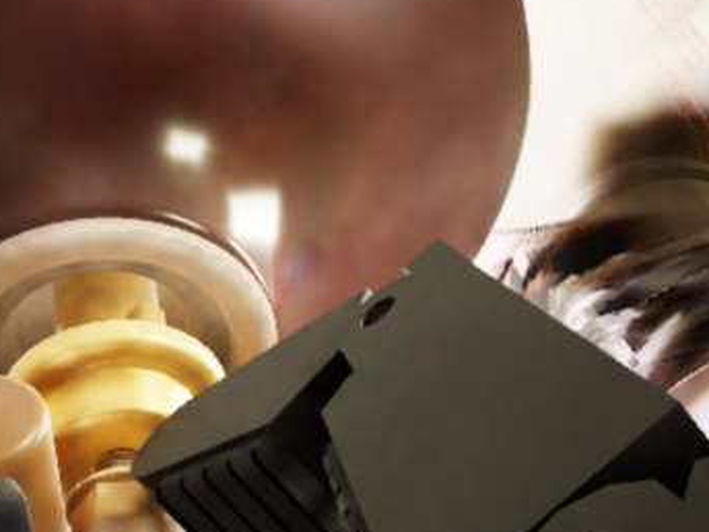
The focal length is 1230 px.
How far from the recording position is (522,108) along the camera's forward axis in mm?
184

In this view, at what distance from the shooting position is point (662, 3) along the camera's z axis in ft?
1.508

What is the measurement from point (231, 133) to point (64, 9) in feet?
0.078

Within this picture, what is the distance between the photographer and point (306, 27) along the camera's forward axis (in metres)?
0.154

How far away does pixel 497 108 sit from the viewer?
180 mm

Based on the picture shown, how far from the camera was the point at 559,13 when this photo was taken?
45.4 centimetres

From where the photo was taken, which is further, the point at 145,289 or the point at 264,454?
the point at 145,289

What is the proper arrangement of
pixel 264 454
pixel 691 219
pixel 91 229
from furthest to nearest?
pixel 691 219, pixel 91 229, pixel 264 454

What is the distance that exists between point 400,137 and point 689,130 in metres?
0.356

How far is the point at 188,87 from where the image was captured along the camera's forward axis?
14.5 cm

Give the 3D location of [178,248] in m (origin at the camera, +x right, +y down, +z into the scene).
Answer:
(-0.019, -0.002, 0.134)

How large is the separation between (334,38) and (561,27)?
1.042 feet

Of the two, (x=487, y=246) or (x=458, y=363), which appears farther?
(x=487, y=246)

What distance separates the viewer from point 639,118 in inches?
19.37

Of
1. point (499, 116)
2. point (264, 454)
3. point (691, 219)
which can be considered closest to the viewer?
point (264, 454)

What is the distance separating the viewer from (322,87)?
0.518 feet

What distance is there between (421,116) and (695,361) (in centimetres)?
30.4

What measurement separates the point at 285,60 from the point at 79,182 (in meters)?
0.033

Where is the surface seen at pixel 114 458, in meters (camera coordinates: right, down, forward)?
(-0.026, 0.021, 0.135)

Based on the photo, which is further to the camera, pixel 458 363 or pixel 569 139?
pixel 569 139

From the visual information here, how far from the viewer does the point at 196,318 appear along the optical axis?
14.5 centimetres

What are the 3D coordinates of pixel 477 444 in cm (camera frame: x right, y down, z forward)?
(0.8, 1.1, 7.9)

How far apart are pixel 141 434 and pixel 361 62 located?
0.057 meters
